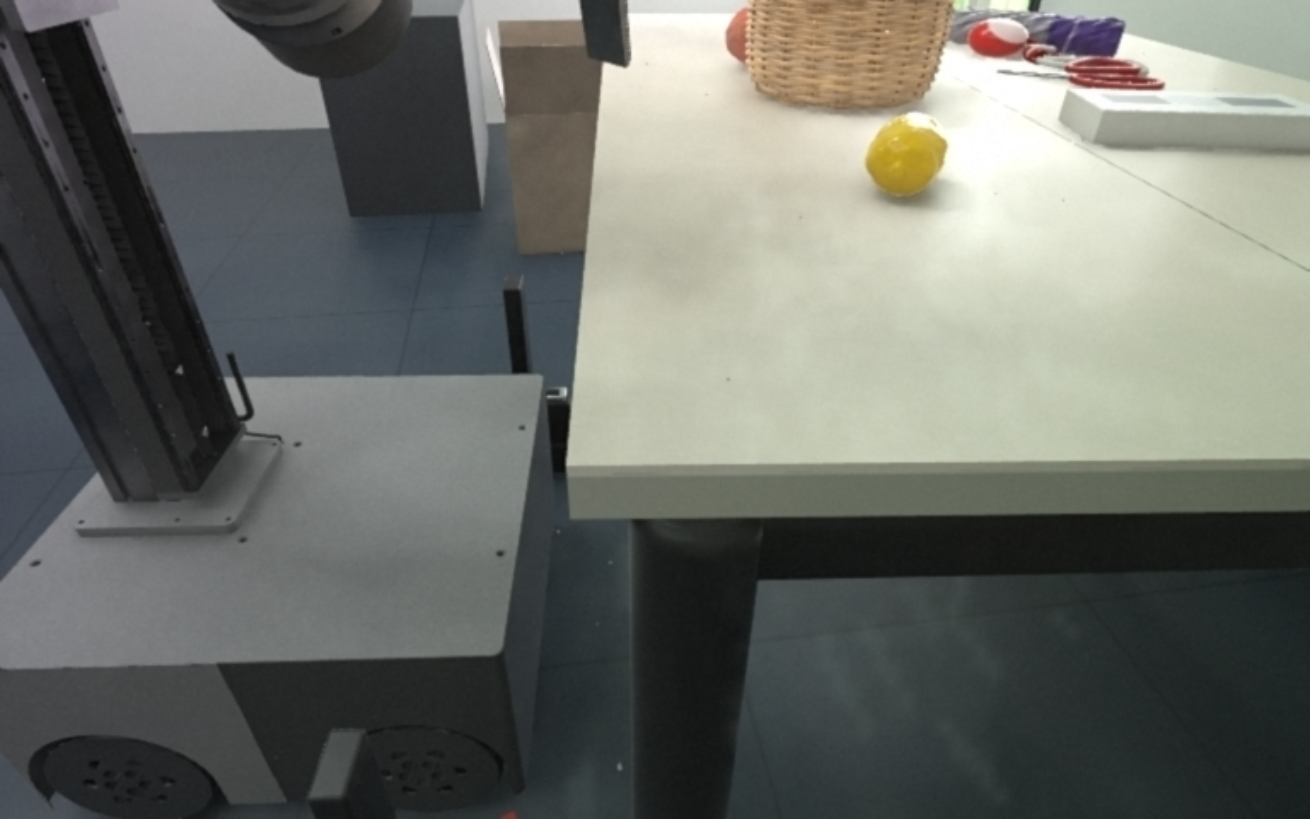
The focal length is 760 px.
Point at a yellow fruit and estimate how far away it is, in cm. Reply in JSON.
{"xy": [894, 171], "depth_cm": 50.3}
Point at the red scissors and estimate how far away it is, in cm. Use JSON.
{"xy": [1121, 70], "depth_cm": 83.1}
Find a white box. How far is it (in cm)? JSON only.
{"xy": [1179, 115], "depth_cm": 61.9}
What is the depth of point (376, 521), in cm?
93.5
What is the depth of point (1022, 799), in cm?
97.9
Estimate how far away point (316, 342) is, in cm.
191.5
